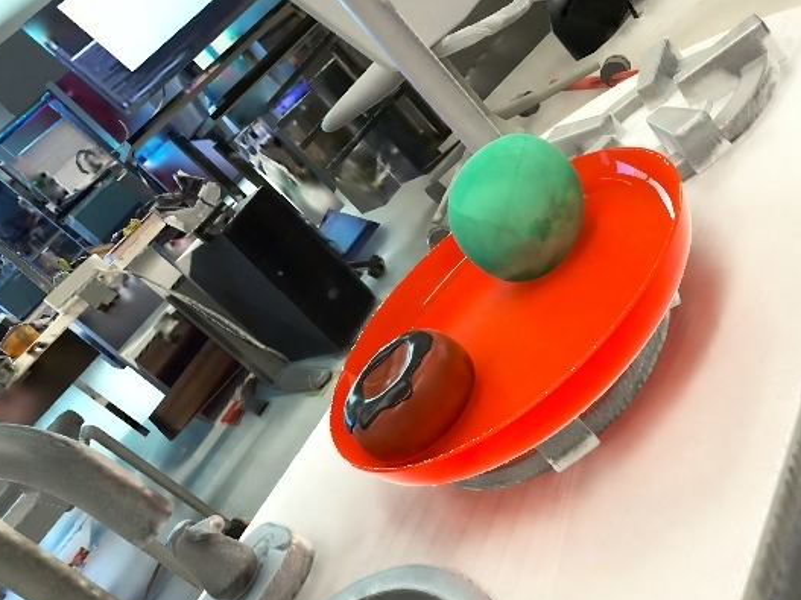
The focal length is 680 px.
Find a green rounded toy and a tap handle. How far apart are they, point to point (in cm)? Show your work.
Green rounded toy: at (499, 216), depth ≈ 28.3 cm
Tap handle: at (227, 558), depth ≈ 32.3 cm
Offset across the image ≈ 19.8 cm
Depth offset = 32.3 - 28.3 = 4.0 cm
Straight-line distance = √(offset across the image² + depth offset²) = √(19.8² + 4.0²) = 20.2 cm
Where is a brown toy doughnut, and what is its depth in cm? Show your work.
Location: (420, 394)
Edge pixels: (358, 446), (460, 344)
Size in the image = √((460 - 358)² + (446 - 344)²) = 144 px
Actual size ≈ 5.8 cm
Distance = focal length × actual size / size in the image = 680 × 5.8 / 144 = 27.4 cm
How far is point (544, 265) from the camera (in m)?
0.29
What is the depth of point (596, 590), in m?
0.21
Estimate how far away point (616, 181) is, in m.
0.32
